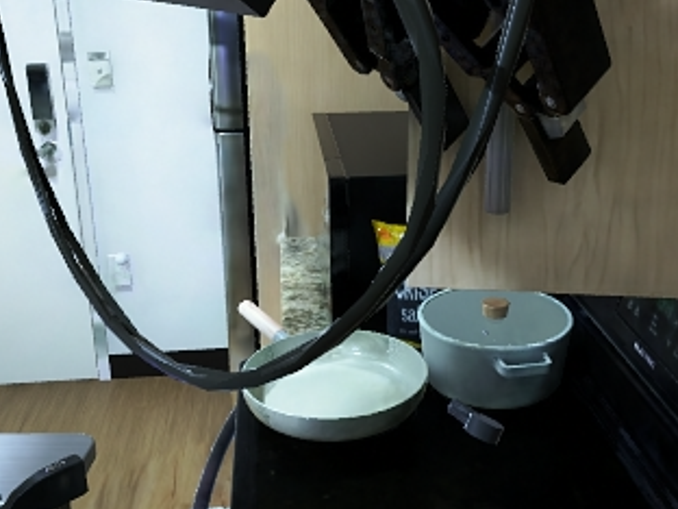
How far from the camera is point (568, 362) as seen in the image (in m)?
1.46

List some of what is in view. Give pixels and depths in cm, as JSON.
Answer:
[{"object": "pot", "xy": [457, 368], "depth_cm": 129.4}]

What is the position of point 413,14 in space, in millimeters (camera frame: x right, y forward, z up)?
(16, 176, 50)

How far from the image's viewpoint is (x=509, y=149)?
38.1cm

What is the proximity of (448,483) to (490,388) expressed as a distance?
180mm

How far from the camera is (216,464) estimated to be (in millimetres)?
1340

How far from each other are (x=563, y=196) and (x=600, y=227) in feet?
0.08

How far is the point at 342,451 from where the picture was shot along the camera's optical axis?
124.5cm

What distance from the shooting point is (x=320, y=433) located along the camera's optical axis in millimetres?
1215

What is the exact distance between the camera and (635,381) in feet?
4.02

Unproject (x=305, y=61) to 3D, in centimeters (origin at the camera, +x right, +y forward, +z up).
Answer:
(-8.3, 214.3, 48.0)

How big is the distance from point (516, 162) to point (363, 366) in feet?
3.47

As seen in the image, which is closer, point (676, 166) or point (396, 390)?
point (676, 166)

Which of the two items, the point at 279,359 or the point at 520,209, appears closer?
the point at 279,359

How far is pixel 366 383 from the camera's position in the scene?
4.552 ft

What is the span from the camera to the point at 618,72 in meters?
0.39

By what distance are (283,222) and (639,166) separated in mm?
1904

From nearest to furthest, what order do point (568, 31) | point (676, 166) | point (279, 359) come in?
1. point (279, 359)
2. point (568, 31)
3. point (676, 166)
